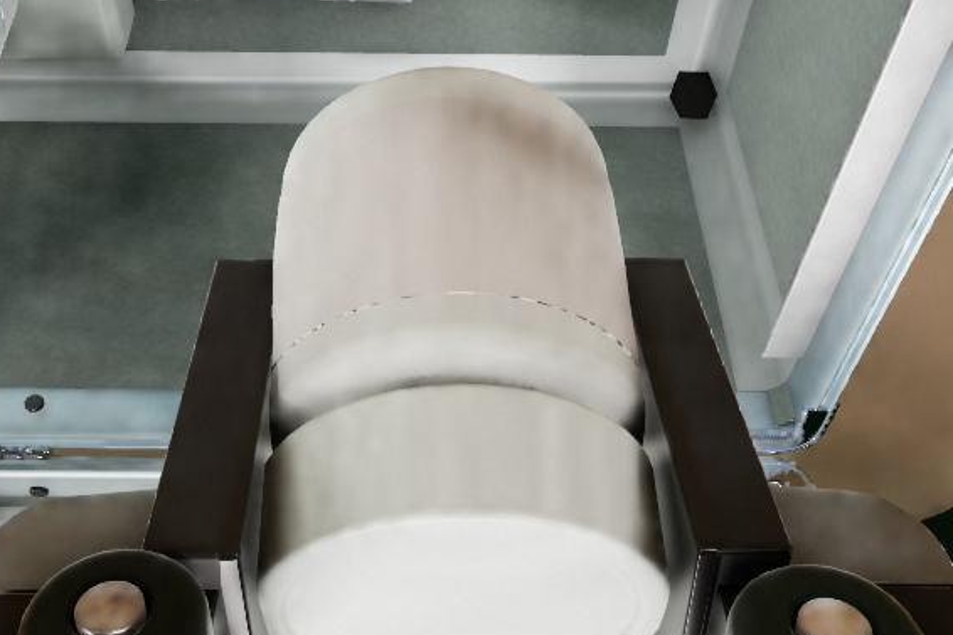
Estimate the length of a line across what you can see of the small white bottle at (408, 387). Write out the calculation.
Actual size ≈ 3.0 cm
Endpoints: (269, 406), (638, 356)
Apparent size = √((638 − 269)² + (406 − 356)²) = 372 px
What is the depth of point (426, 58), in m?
0.322
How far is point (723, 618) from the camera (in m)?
0.076
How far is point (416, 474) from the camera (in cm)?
7.8
